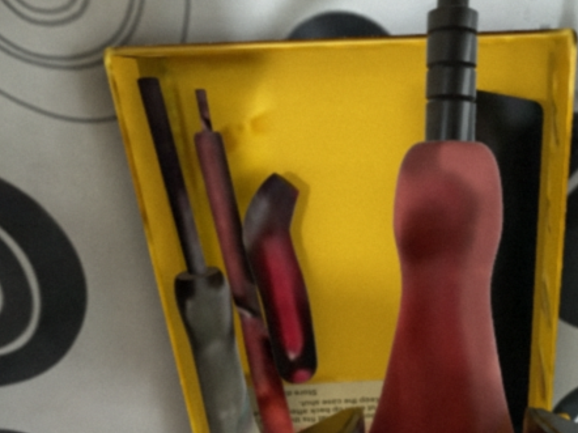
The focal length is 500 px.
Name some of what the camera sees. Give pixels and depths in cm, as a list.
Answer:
- red handled screwdriver (429, 400): 6.1 cm
- red knife (272, 199): 13.1 cm

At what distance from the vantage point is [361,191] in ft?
0.437

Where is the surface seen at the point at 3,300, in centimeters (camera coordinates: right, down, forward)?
(-7.7, 2.7, 16.5)

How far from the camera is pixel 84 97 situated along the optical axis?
0.477 feet

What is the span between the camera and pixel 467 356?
2.39 inches

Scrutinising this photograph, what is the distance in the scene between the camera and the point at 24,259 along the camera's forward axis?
0.160 metres

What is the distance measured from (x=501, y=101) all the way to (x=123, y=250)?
0.355 feet

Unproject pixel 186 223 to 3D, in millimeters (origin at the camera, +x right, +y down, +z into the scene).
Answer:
(-23, 3, 137)

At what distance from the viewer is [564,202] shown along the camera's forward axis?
111mm

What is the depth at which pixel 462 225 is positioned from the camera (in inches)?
2.35

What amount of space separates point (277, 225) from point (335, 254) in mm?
18

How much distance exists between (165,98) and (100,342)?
0.075 meters

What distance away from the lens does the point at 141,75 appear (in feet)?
0.454

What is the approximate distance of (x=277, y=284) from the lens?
0.136m
